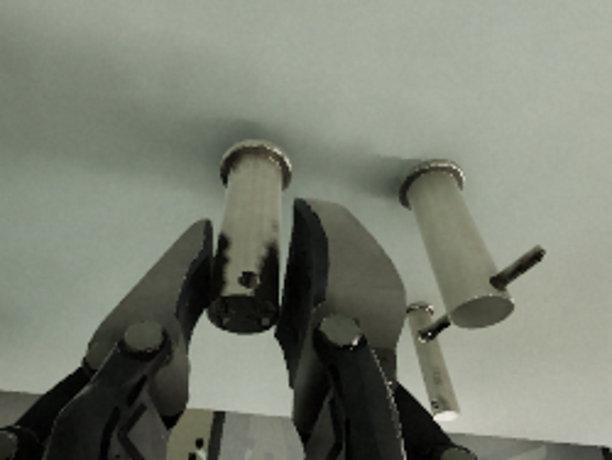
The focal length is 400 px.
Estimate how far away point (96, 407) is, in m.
0.065
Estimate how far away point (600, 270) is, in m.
0.211
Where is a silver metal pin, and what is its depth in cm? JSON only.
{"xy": [248, 294], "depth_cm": 10.0}
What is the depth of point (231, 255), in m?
0.109
